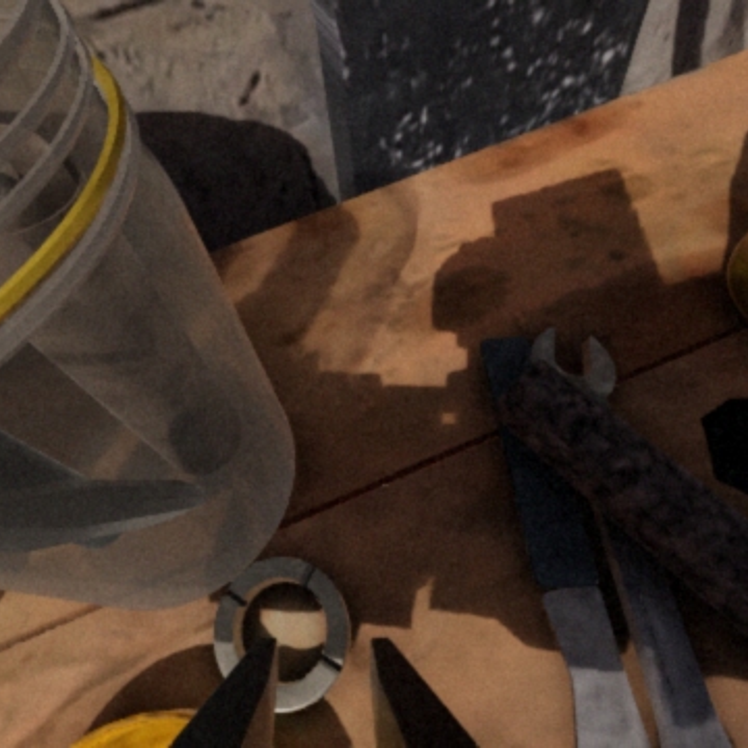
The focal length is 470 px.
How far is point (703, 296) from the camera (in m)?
0.186
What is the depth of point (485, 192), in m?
0.231
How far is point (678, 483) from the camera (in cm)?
12.3
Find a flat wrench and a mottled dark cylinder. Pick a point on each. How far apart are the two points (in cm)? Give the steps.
Flat wrench: at (562, 562), depth ~ 14.1 cm
Mottled dark cylinder: at (574, 426), depth ~ 13.2 cm
Offset in the image plane ~ 4.1 cm
Depth offset = 14.1 - 13.2 = 0.9 cm
Straight-line distance = sqrt(offset in the image plane**2 + depth offset**2) = sqrt(4.1**2 + 0.9**2) = 4.2 cm
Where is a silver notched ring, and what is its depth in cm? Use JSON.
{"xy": [283, 566], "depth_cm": 14.6}
